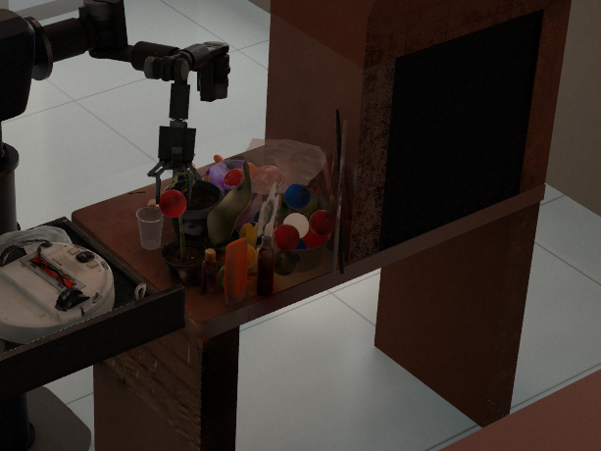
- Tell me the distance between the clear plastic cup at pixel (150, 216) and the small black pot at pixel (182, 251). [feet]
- about 0.6 feet
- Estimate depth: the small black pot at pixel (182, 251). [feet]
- about 15.4 feet
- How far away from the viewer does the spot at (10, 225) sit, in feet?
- about 16.3 feet
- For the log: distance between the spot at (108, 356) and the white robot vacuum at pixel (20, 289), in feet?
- about 1.0 feet
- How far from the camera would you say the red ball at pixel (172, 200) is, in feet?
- about 14.6 feet
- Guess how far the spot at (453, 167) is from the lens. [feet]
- about 16.2 feet
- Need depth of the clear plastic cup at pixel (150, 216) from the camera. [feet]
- about 15.9 feet
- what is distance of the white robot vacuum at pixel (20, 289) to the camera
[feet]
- about 14.7 feet
